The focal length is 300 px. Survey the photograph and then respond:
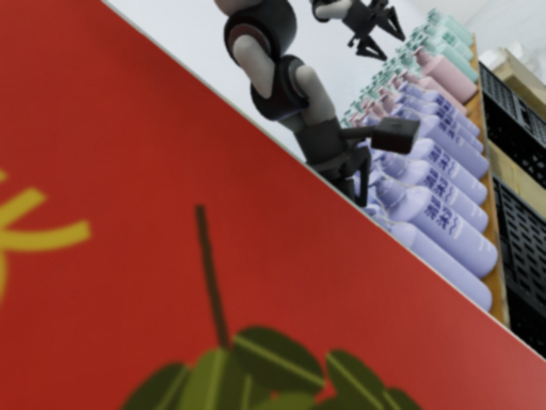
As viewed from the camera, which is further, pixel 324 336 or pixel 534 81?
pixel 534 81

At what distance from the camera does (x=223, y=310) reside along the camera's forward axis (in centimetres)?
20.9

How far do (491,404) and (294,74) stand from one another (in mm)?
376

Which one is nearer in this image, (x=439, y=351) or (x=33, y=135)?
(x=33, y=135)

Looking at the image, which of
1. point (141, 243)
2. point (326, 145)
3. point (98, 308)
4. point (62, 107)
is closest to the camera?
point (98, 308)

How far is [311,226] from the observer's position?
285 mm

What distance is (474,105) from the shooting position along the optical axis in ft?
2.774

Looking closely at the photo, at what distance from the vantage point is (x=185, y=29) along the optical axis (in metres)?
1.538

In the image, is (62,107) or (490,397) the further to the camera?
(490,397)

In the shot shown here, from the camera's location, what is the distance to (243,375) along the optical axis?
0.196 m

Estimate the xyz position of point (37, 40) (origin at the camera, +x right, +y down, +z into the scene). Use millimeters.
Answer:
(-192, -135, 242)

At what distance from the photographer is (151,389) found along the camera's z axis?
17.0 cm

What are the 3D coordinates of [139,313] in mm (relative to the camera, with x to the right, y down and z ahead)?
(-83, 68, 185)

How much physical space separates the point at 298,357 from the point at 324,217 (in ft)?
0.436

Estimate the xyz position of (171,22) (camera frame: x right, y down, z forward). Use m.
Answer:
(-0.520, -0.928, 1.509)

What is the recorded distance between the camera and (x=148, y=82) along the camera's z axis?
0.903 ft

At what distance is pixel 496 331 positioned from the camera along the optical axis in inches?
13.45

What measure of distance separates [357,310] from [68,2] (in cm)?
38.8

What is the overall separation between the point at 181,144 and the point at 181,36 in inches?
59.84

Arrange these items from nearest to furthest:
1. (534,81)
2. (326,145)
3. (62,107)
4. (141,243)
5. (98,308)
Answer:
(98,308) → (141,243) → (62,107) → (326,145) → (534,81)

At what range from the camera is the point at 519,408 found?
30.1 cm

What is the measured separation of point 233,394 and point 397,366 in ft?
0.492

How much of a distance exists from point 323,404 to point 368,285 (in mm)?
112
